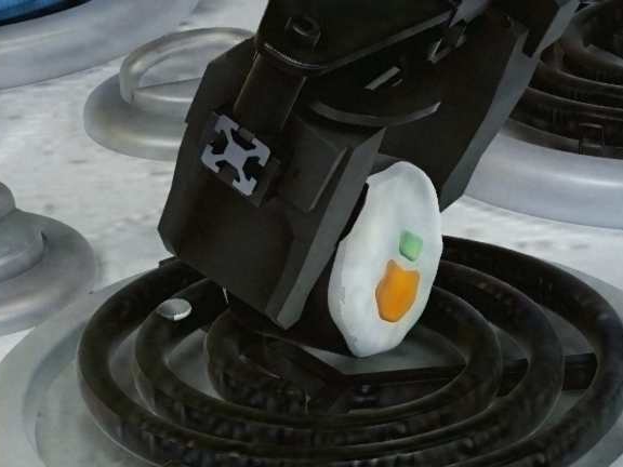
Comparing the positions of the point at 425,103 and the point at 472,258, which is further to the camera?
the point at 472,258

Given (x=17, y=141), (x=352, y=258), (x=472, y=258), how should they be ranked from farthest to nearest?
(x=17, y=141), (x=472, y=258), (x=352, y=258)

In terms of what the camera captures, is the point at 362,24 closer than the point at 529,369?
Yes

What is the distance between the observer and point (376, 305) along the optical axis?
516 mm

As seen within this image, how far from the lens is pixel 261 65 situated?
18.15 inches

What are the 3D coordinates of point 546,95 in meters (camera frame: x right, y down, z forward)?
(0.050, -0.029, 0.633)

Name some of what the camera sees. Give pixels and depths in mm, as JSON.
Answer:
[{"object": "stove knob", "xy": [3, 239], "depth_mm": 599}]

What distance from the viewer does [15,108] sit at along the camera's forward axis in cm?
69.1

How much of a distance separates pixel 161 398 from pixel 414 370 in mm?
48

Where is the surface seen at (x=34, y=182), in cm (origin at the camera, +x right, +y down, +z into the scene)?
(-6.1, -1.1, 65.2)

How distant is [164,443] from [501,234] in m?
0.132

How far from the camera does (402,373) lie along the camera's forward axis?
0.536m

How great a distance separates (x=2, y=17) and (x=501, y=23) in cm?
21.2

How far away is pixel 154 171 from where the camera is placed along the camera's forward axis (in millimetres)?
654

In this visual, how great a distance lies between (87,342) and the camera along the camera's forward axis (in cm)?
53.9

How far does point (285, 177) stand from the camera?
1.557 feet

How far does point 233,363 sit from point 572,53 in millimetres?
159

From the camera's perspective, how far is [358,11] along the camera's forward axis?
471mm
